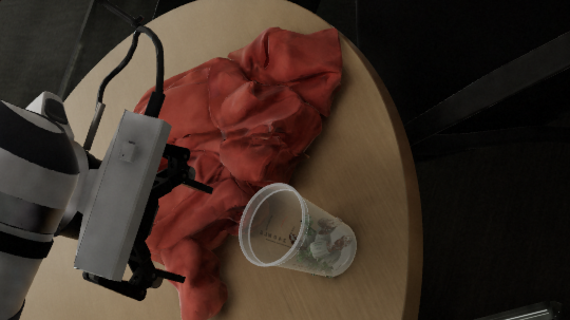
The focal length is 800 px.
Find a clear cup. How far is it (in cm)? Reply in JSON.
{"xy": [335, 249], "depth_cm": 88.2}
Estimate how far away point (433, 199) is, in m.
1.747
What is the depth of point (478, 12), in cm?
120.9
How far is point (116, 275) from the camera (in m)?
0.627
